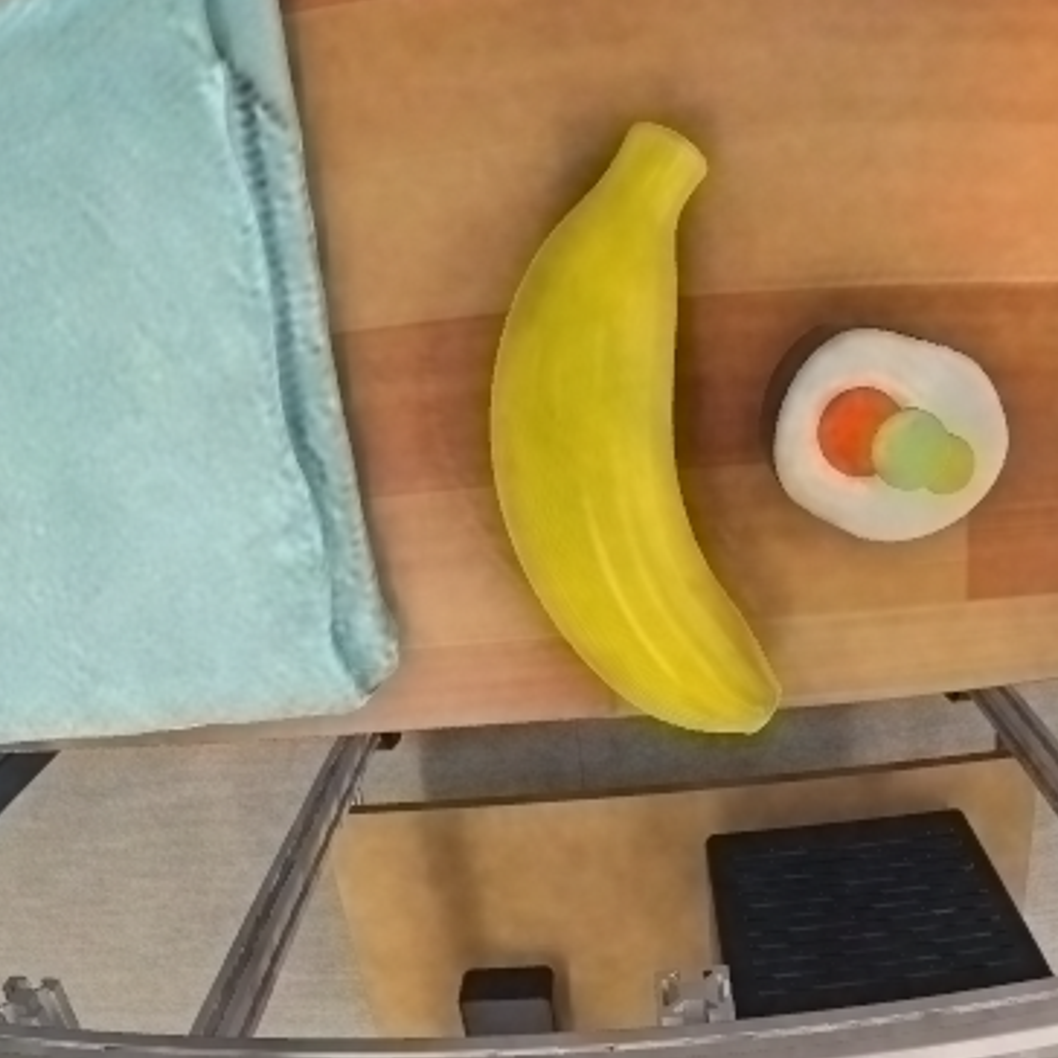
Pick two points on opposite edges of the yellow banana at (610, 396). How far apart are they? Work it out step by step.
Physical size ≈ 8.4 cm
Edges: (583, 201), (656, 717)
Apparent size = √((656 − 583)² + (717 − 201)²) = 521 px
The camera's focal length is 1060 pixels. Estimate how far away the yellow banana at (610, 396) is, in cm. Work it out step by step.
Distance from the camera = focal length × physical size / apparent size = 1060 × 8.4 / 521 = 17.1 cm
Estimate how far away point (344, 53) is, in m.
0.162
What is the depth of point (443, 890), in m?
0.634
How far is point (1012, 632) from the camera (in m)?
0.198
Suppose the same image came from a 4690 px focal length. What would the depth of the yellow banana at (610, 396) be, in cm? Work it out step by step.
Distance from the camera = focal length × physical size / apparent size = 4690 × 8.4 / 521 = 75.6 cm
